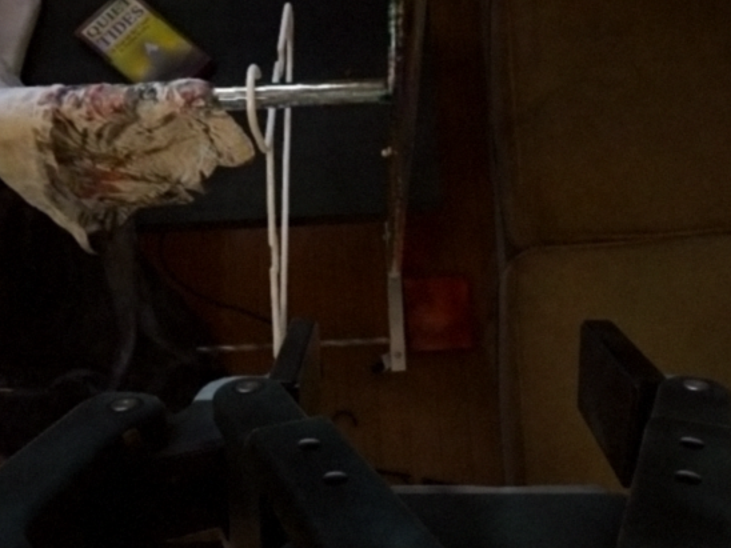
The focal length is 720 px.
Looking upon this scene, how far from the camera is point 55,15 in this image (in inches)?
42.37

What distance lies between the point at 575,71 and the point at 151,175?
628 millimetres

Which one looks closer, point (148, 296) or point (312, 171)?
point (312, 171)

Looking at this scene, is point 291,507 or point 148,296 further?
point 148,296

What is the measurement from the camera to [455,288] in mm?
1413

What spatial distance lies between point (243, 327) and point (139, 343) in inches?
12.04

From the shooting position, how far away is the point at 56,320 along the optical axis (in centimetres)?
112.6

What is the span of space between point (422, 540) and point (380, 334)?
4.438 feet

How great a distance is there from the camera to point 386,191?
1.007m

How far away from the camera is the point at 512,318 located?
0.994 meters

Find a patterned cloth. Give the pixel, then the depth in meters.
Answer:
[116, 178], 0.768 meters

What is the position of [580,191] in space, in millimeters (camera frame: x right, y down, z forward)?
(301, -116, 989)

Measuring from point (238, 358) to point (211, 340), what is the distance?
62 mm

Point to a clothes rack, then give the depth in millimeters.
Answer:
(408, 3), 452 millimeters

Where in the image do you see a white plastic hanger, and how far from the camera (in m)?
(263, 146), 0.641 m

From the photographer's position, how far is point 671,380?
0.120 m

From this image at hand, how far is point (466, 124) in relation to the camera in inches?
59.24

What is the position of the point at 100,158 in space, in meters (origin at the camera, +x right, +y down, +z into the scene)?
(-0.254, -0.112, 0.689)

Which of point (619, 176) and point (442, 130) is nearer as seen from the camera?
point (619, 176)

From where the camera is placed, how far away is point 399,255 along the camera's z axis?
3.780 feet
